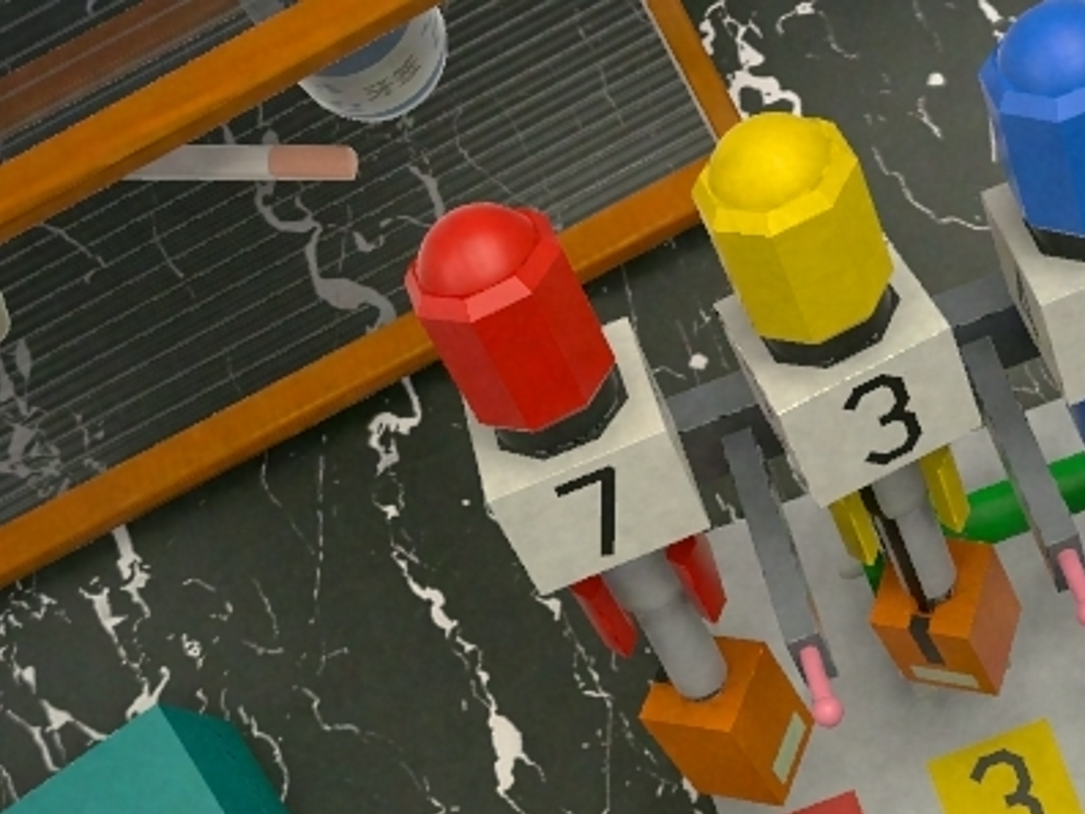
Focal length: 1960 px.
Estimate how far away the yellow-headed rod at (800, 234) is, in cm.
44.1
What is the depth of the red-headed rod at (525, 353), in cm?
46.7
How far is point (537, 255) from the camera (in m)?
0.438
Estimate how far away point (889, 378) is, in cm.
46.6
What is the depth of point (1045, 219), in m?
0.456
